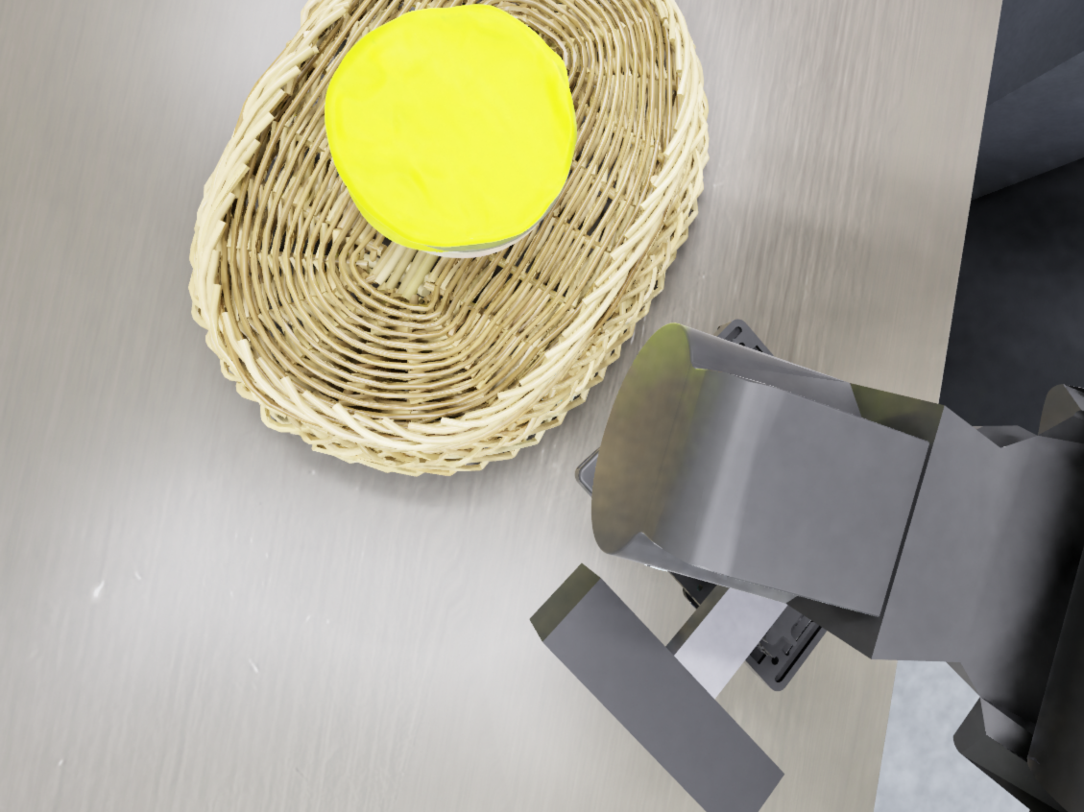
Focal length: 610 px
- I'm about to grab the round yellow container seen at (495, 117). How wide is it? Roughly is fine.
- Side to side, the width of the round yellow container seen at (495, 117) is about 9 cm.
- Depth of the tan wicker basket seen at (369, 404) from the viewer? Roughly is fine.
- From the lens, the tan wicker basket seen at (369, 404) is about 26 cm away.
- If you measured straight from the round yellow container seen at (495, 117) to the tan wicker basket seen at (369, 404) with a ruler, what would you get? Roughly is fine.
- The direct distance between the round yellow container seen at (495, 117) and the tan wicker basket seen at (369, 404) works out to 13 cm.
